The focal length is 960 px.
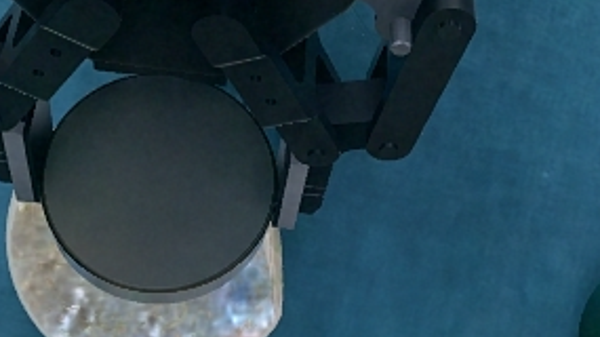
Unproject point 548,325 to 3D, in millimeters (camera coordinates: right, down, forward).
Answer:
(123, 77, 467)

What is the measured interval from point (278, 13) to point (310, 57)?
0.032 metres

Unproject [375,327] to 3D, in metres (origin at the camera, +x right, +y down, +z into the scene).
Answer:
(0.036, 0.076, 0.456)

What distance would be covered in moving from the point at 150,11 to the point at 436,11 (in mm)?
62

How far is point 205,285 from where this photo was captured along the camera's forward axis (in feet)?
0.894

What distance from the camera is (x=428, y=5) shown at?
0.685 feet

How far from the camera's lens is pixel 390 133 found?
0.243 m

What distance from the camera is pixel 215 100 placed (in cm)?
28.8

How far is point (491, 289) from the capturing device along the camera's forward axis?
1.540 feet

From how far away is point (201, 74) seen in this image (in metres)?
0.231

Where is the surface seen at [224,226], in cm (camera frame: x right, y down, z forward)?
(-2.1, 1.6, 27.6)

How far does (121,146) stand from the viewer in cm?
28.0

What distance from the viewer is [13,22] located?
23.6 centimetres

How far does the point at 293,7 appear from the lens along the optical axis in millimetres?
209

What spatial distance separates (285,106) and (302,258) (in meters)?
0.241
